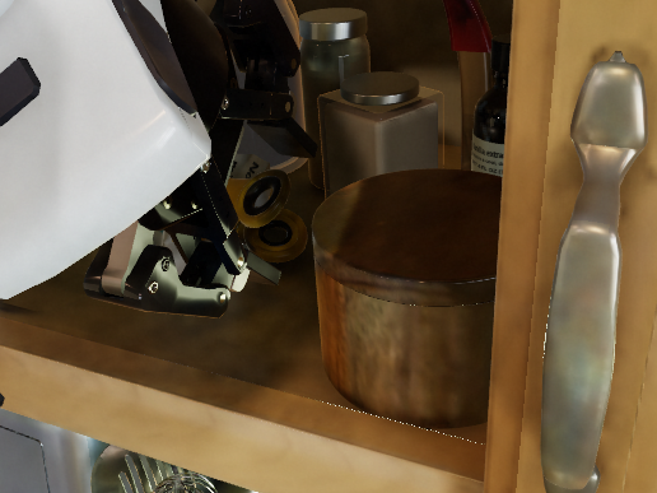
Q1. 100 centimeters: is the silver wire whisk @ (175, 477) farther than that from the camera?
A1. No

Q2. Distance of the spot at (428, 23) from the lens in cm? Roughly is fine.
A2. It's 49 centimeters away.

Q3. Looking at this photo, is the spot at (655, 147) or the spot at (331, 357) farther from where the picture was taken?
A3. I think the spot at (331, 357).

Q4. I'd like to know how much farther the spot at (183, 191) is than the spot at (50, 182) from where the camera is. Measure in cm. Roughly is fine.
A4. Approximately 12 centimeters.

